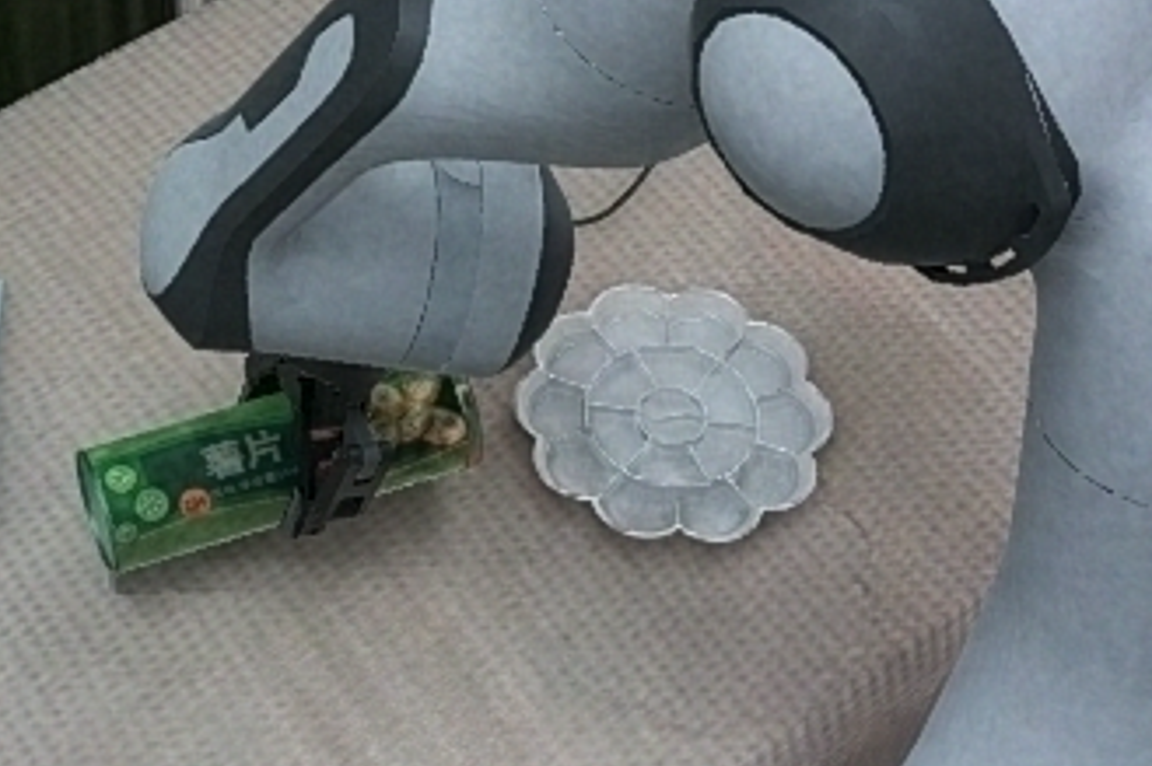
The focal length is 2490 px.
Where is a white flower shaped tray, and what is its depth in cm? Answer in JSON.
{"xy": [691, 456], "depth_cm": 139.6}
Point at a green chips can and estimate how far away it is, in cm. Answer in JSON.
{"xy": [208, 491], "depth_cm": 128.0}
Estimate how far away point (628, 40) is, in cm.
80.8
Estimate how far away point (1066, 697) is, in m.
0.795
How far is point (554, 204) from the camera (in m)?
1.074
